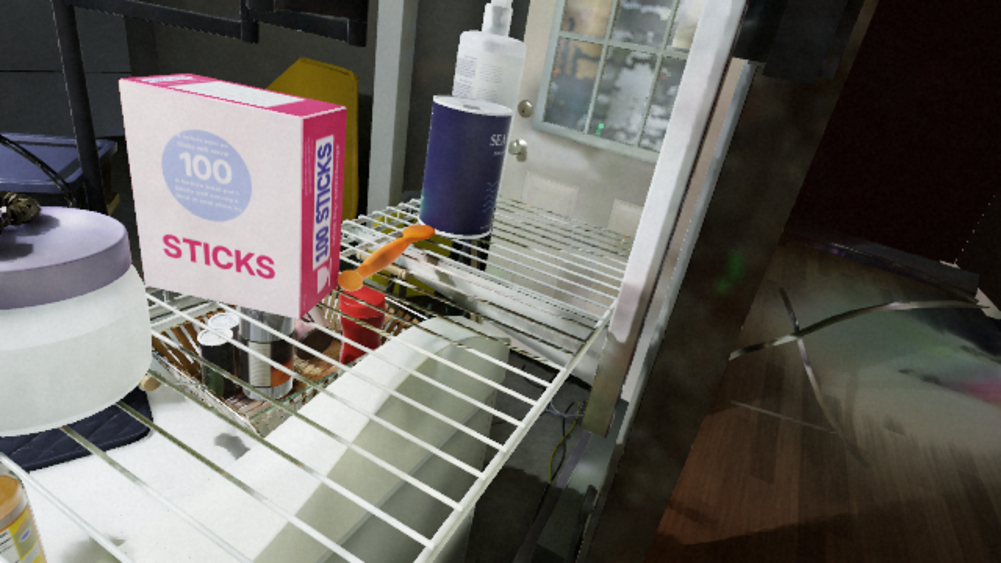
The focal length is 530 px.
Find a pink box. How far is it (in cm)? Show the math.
Position in the image: (269, 247)
Edges: (223, 301), (233, 83)
Apparent size = √((233 − 223)² + (301 − 83)²) = 218 px
True size ≈ 15.2 cm
Depth = focal length × true size / apparent size = 530 × 15.2 / 218 = 37.0 cm
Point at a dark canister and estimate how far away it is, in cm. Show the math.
Position in the image: (451, 155)
Edges: (451, 237), (474, 98)
Apparent size = √((474 − 451)² + (237 − 98)²) = 141 px
True size ≈ 15.4 cm
Depth = focal length × true size / apparent size = 530 × 15.4 / 141 = 57.9 cm
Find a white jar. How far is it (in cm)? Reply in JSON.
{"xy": [77, 380], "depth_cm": 25.4}
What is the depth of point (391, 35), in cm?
198.3
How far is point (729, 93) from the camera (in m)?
1.598
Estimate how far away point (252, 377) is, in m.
0.708
